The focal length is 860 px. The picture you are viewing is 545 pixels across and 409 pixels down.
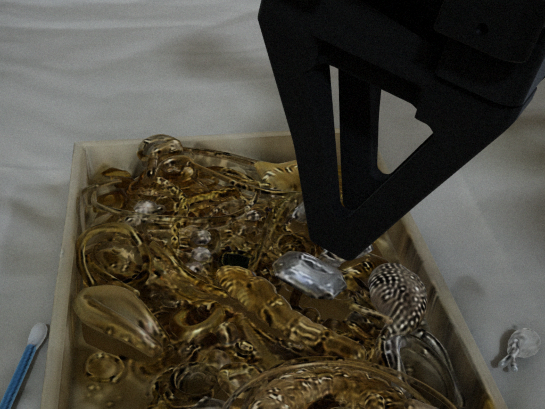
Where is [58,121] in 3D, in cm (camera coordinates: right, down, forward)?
(-10.3, -4.0, 41.2)

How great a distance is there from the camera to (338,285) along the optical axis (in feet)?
0.911

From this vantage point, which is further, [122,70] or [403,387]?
[122,70]

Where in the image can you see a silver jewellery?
(521, 342)

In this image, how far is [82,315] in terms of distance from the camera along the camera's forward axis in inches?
10.43

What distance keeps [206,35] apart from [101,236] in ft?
0.742

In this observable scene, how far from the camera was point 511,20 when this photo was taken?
0.534ft

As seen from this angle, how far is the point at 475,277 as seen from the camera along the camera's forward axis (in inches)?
12.30

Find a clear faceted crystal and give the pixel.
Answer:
(308, 278)

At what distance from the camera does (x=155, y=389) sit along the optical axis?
0.251 metres

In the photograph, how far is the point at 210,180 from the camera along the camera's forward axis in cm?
35.1

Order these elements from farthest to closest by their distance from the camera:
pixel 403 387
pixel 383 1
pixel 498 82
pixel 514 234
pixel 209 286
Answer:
pixel 514 234 → pixel 209 286 → pixel 403 387 → pixel 383 1 → pixel 498 82

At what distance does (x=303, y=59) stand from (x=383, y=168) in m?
0.136

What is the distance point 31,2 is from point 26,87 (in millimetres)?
129

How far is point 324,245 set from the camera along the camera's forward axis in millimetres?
252

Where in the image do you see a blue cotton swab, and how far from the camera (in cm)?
[20, 370], 25.8 cm

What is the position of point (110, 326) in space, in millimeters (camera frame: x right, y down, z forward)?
(-49, 37, 261)

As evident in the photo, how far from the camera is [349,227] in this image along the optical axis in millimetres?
242

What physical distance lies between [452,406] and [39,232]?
0.577 ft

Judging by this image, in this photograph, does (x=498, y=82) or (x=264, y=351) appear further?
(x=264, y=351)

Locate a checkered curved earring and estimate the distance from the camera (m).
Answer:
(386, 279), 0.271 m
